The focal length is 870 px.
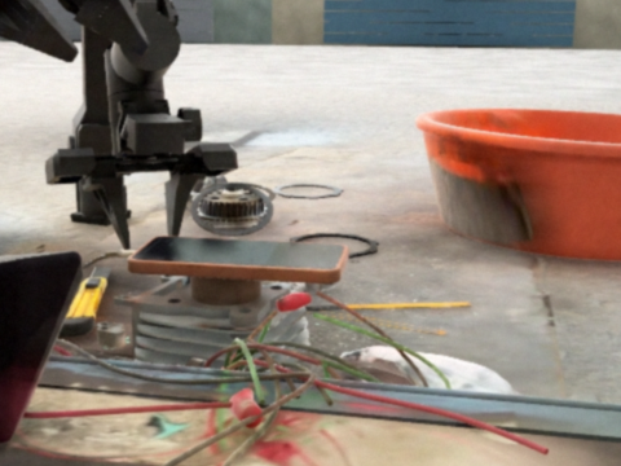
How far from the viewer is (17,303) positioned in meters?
0.409

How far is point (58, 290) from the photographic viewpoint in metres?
0.430

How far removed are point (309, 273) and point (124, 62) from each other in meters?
0.289

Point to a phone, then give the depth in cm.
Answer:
[304,263], 67.4 cm

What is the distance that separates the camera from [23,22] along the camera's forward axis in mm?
589

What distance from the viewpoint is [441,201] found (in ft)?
4.010

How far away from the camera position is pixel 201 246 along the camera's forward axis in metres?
0.718

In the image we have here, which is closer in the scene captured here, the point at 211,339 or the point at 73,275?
the point at 73,275

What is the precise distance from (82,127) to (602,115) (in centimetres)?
83.0

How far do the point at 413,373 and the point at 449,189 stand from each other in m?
0.550

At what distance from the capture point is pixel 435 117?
1.312 metres

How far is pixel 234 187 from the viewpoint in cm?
125.8

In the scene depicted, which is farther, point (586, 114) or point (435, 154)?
point (586, 114)

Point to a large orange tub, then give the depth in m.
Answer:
(575, 159), 1.025 m

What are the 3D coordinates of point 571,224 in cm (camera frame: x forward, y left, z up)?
(106.3, -31.7, 1.0)

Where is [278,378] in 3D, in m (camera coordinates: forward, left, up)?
(0.480, 0.018, -0.080)

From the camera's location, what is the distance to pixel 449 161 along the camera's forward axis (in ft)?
3.784

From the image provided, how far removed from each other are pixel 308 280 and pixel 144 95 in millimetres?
312

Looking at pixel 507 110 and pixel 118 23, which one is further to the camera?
pixel 507 110
